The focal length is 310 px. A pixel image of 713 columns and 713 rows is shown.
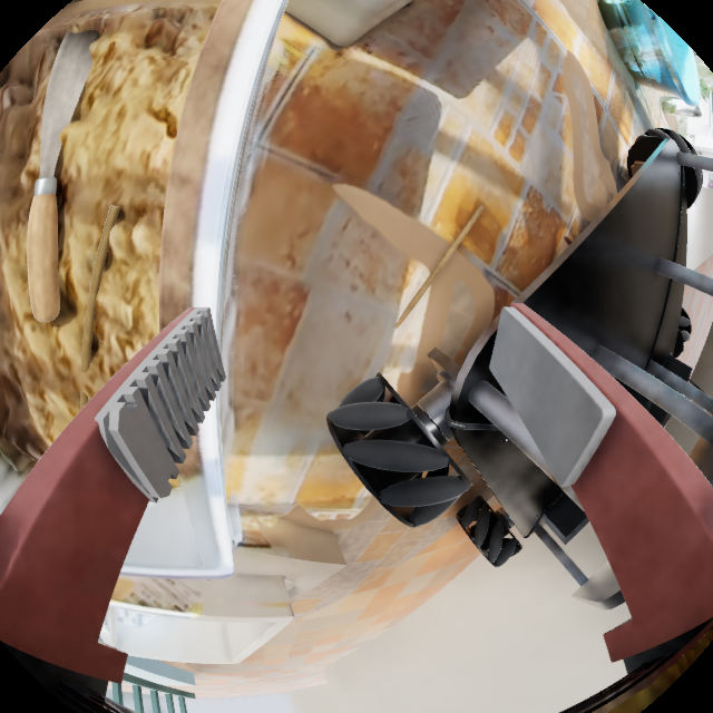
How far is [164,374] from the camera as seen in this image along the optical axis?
48mm

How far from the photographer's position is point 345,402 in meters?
0.298

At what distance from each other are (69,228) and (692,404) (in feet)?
1.592

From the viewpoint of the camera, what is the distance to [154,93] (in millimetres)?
102

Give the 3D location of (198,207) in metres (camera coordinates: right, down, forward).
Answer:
(-0.050, -0.047, 0.083)

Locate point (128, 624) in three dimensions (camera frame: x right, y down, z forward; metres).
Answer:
(-0.455, 0.535, 0.340)

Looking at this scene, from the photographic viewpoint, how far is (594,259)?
0.684ft

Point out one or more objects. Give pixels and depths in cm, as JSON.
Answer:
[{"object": "thin brown stick", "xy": [86, 341], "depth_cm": 14.5}, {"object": "scraper knife", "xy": [45, 248], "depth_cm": 10.5}]

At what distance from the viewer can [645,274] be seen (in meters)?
0.261

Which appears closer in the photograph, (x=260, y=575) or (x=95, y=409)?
(x=95, y=409)

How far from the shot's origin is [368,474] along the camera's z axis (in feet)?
0.801

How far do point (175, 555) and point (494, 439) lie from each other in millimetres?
275

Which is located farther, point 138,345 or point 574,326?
point 574,326

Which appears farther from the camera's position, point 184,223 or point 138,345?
point 138,345

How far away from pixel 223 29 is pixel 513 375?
0.446 feet

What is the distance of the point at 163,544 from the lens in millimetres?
166

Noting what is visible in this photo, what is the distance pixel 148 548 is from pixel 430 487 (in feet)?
0.715

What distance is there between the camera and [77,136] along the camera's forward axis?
0.092m
